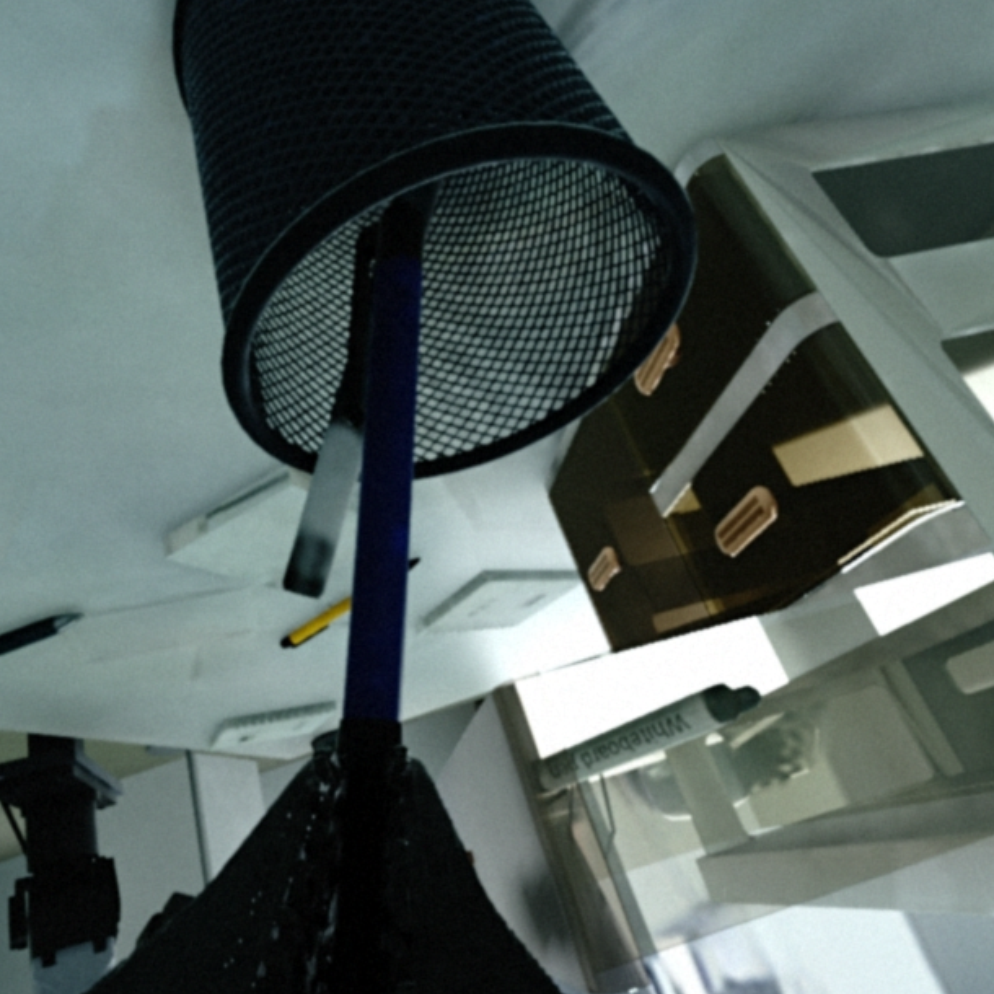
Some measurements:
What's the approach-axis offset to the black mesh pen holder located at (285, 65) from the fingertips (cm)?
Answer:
Around 6.2 cm.
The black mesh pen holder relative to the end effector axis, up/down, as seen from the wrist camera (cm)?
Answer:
Up by 9.1 cm.
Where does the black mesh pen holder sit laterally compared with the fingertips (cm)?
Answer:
Left by 1.5 cm.
